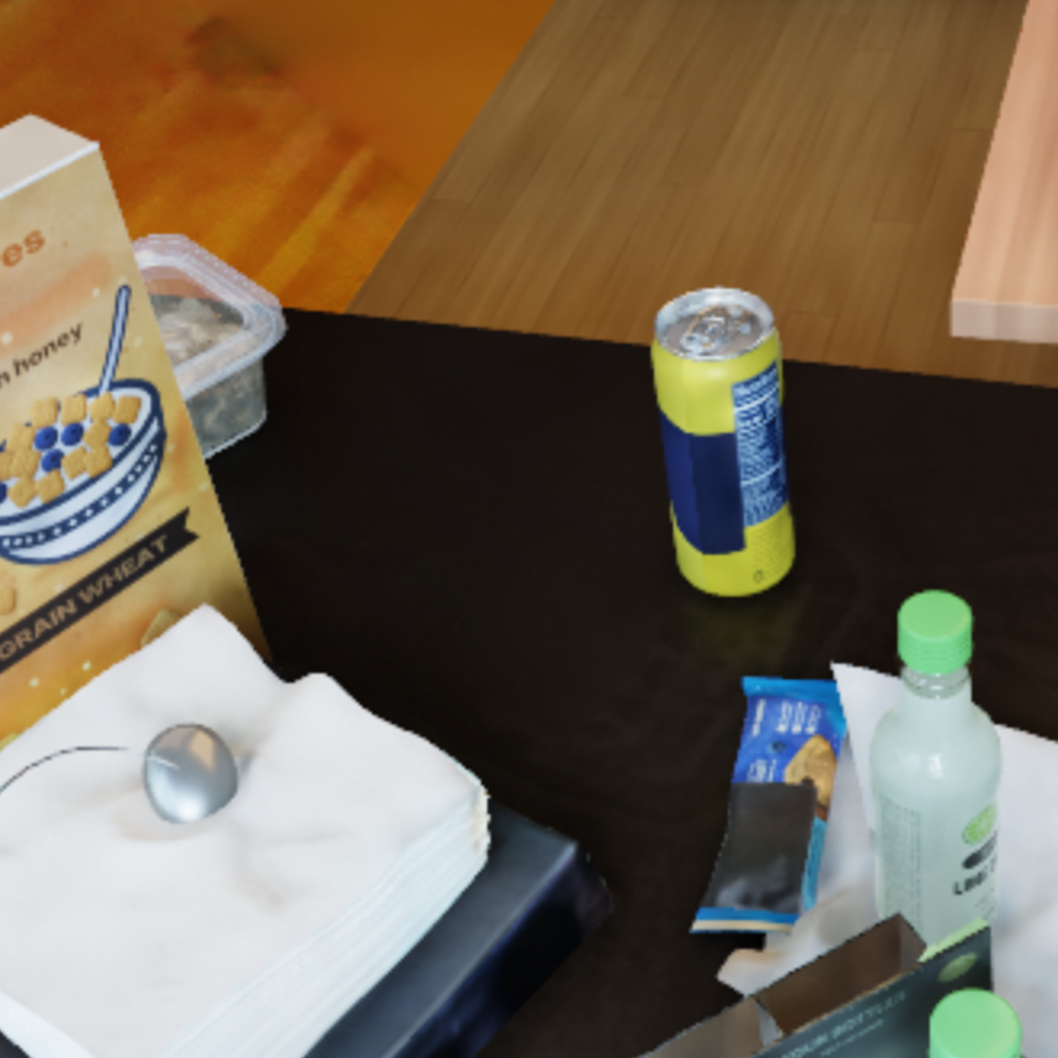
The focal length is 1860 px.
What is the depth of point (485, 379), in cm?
105.7
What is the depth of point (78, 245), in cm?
72.0
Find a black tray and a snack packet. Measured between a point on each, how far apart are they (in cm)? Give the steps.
Black tray: at (524, 892), depth ≈ 72.4 cm
Snack packet: at (771, 848), depth ≈ 76.3 cm
Offset in the image plane ≈ 9.9 cm
Depth offset = 76.3 − 72.4 = 3.9 cm
Total distance = √(offset in the image plane² + depth offset²) = √(9.9² + 3.9²) = 10.6 cm
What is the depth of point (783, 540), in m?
0.886
